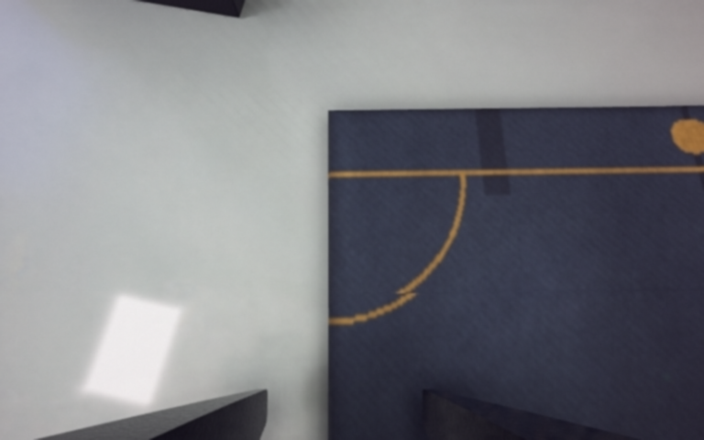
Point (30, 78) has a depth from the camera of 15.3 centimetres.
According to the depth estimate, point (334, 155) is 13.9 centimetres from the camera.
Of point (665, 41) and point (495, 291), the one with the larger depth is point (665, 41).
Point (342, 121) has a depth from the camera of 14.2 centimetres.
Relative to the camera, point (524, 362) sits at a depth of 12.0 centimetres.
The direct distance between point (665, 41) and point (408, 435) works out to 20.9 centimetres.
